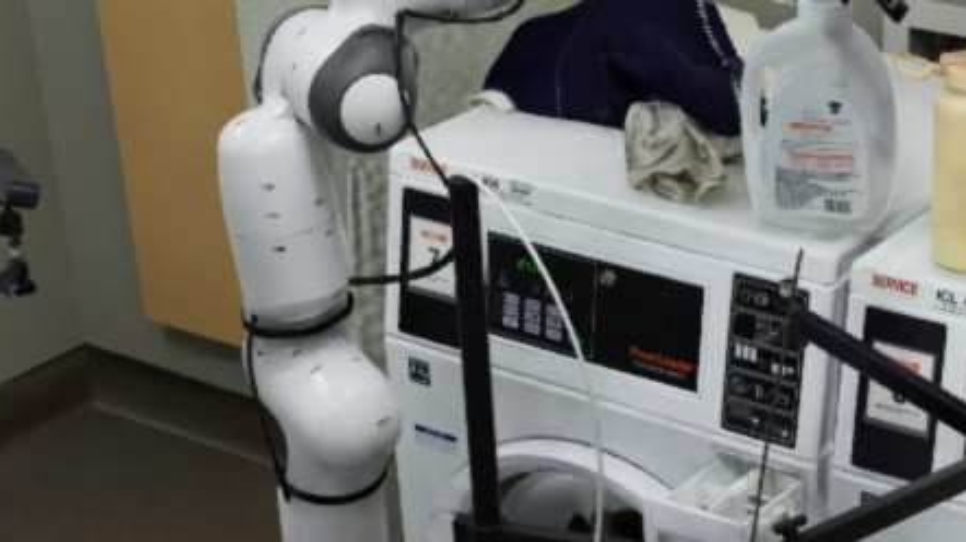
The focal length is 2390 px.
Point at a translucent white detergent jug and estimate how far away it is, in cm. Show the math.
Location: (844, 108)
Edges: (741, 118), (895, 118)
Apparent size = 895 − 741 = 154 px
Physical size ≈ 18.7 cm
Distance = focal length × physical size ÷ apparent size = 2390 × 18.7 ÷ 154 = 290.2 cm
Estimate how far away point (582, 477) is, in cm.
301.8
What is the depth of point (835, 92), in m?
2.711
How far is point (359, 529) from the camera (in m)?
2.480
